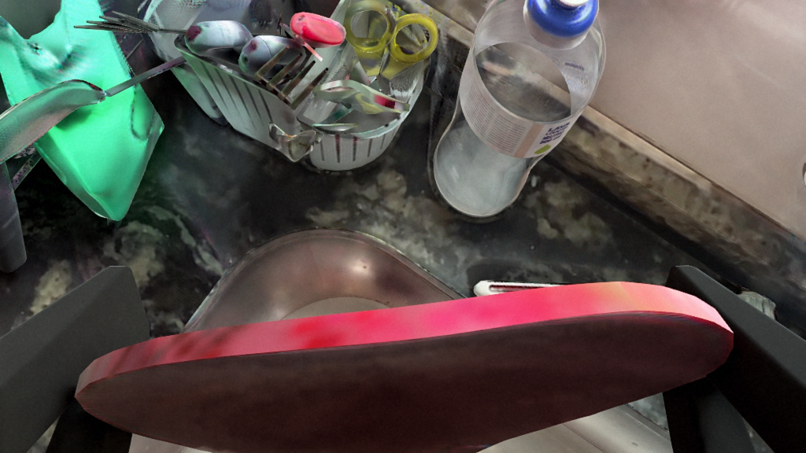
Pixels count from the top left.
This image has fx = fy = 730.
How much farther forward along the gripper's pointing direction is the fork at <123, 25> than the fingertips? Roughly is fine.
9 in
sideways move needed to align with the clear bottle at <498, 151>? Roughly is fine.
right: 2 in
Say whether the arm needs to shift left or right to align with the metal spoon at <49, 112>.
left
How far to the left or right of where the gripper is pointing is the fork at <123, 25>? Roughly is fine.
left: 5 in
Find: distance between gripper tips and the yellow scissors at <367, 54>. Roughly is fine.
13 in
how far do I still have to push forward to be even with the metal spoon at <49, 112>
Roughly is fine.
9 in
